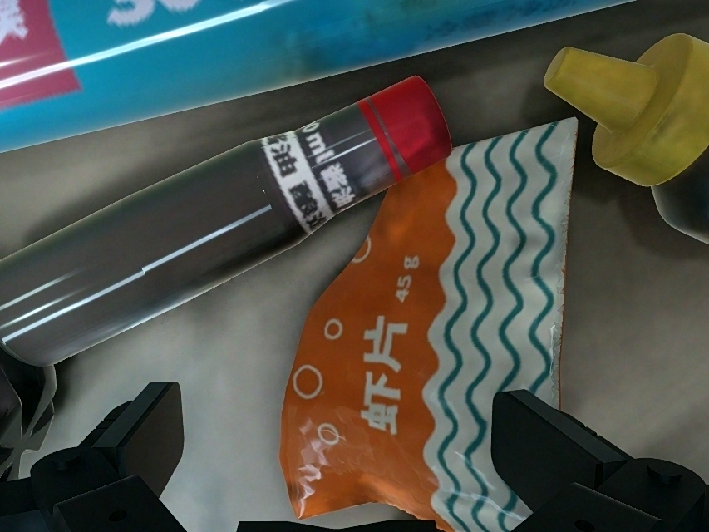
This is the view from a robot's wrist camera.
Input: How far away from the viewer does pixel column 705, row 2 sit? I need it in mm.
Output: 167 mm
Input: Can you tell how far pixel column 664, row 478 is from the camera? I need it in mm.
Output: 92 mm
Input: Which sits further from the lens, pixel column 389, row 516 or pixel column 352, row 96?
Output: pixel column 389, row 516
